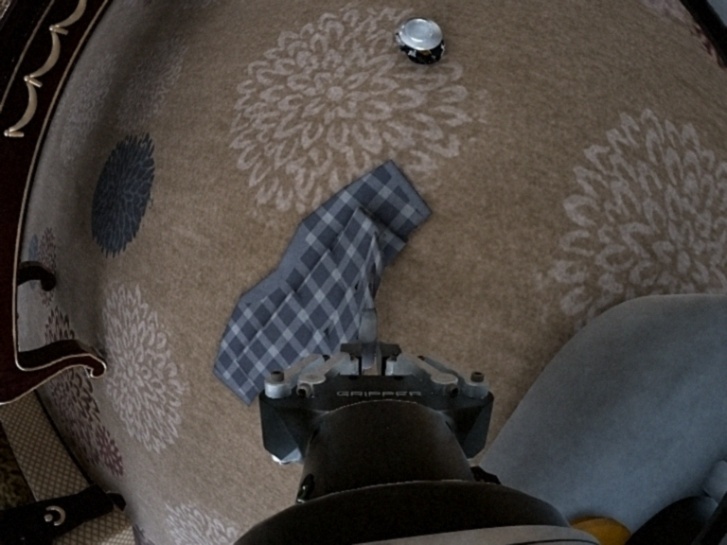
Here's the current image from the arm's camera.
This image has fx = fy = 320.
[request] what depth is the small crumpled container seen at (423, 36) at
[centimetres]
[reply] 36.4
[request] how much farther is point (243, 411) compared to point (493, 120)
[centimetres]
[reply] 11.3
[request] Estimate how far from the lens point (443, 459) is. [centimetres]
[reply] 6.1
[request] Which is farther away in this picture, point (687, 115) or point (690, 339)?
[reply] point (687, 115)
[request] Of the two, point (414, 174) and point (236, 421), which is closest to the camera?
[reply] point (414, 174)
[request] Can you estimate how far point (243, 411) is from the small crumpled container seen at (423, 36) (centimetres)?
[reply] 66.3
[request] In the actual world, point (690, 339) is how far from point (687, 115) (centimetres)?
[reply] 44.6
